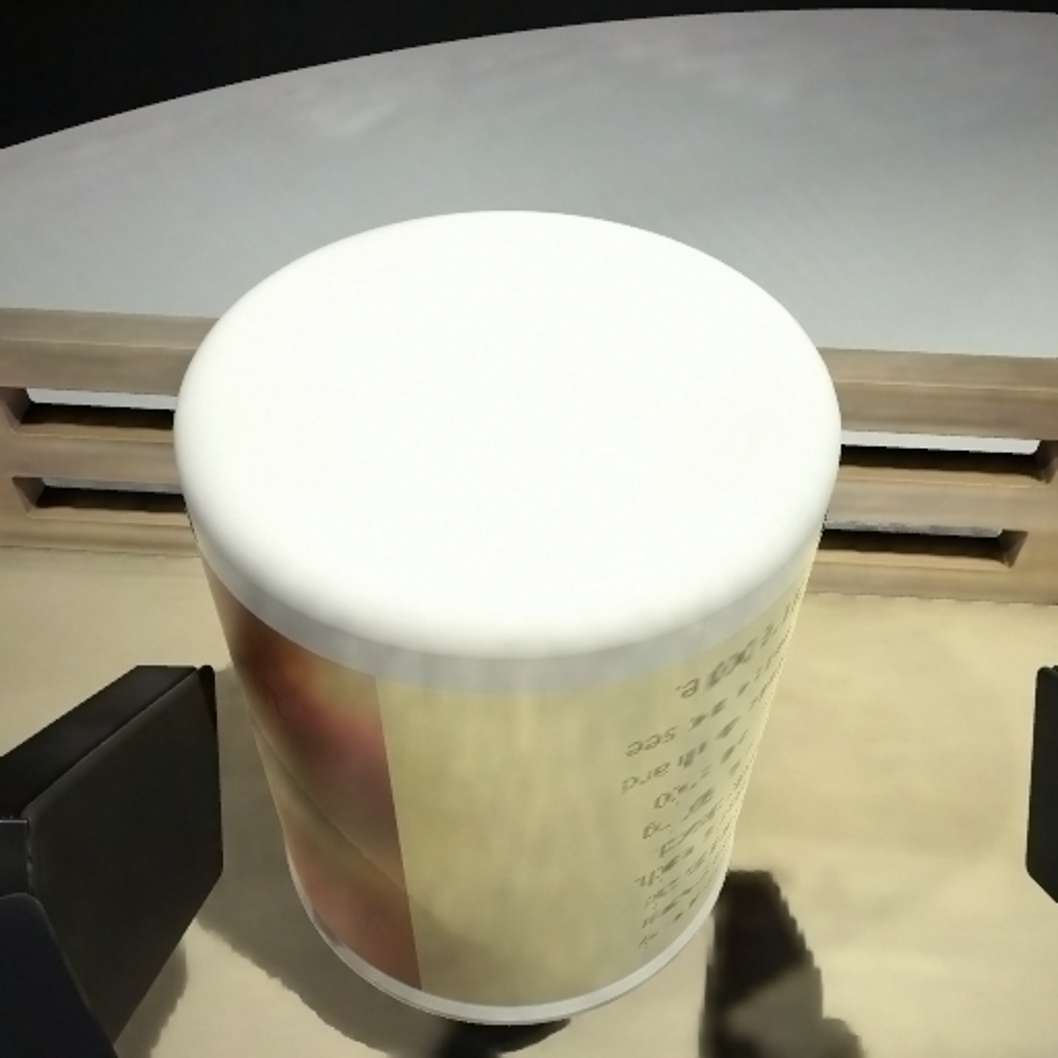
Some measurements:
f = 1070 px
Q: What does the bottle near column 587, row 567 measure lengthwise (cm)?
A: 8.2 centimetres.
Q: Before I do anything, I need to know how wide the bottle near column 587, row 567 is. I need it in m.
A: 0.049 metres.
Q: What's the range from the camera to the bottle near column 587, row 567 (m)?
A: 0.072 metres.
